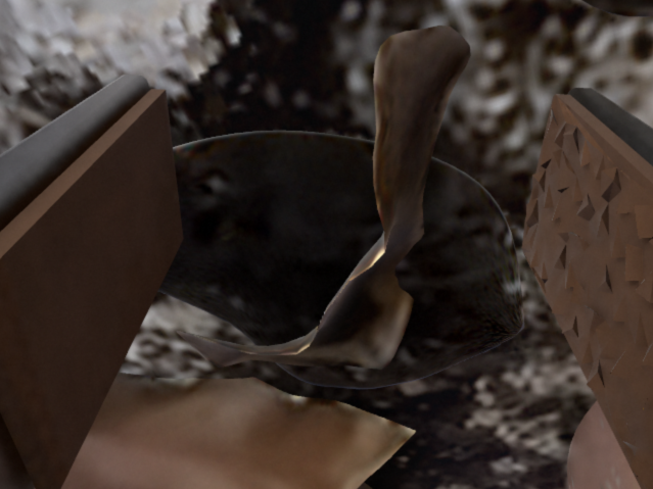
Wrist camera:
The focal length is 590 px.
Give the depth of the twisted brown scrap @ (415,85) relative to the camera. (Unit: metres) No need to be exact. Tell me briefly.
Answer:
Depth: 0.09m.
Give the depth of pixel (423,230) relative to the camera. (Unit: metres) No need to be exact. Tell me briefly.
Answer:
Depth: 0.11m.
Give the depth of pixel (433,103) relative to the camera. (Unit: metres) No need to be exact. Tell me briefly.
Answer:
Depth: 0.09m.
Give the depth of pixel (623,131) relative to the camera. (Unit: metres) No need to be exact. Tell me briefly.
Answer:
Depth: 0.07m.
